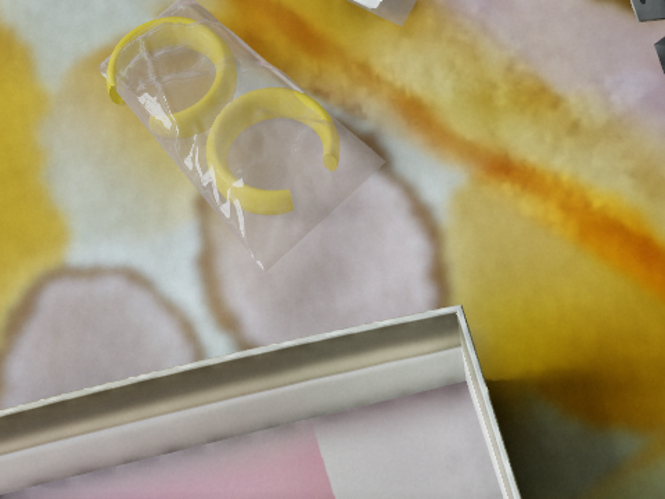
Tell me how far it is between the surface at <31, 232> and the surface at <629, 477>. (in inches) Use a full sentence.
The estimated distance from the surface at <629, 477> to the surface at <31, 232> is 7 inches.

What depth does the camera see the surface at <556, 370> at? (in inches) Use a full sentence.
The z-distance from the camera to the surface at <556, 370> is 16 inches.

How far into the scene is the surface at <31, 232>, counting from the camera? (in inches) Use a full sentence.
The estimated depth of the surface at <31, 232> from the camera is 17 inches.

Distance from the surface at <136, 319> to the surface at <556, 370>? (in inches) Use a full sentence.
Between the surface at <556, 370> and the surface at <136, 319>, the distance is 4 inches.

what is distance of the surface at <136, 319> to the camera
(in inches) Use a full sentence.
The camera is separated from the surface at <136, 319> by 16 inches.

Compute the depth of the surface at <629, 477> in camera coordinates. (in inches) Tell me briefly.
The depth at the surface at <629, 477> is 15 inches.

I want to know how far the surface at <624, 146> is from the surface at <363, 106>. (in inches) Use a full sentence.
In the real scene, the surface at <624, 146> and the surface at <363, 106> are separated by 3 inches, point to point.

